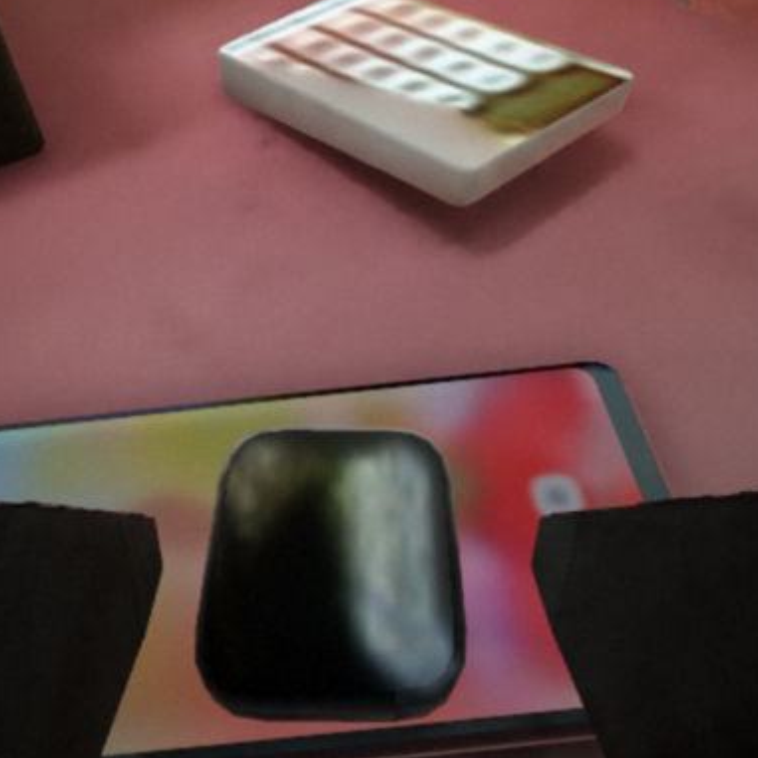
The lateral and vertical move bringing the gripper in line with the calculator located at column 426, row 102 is 2 cm right and 5 cm up.
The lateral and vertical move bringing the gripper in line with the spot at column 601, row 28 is 10 cm right and 7 cm up.
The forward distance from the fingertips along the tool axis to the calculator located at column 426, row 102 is 12 cm.
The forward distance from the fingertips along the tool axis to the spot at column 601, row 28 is 22 cm.
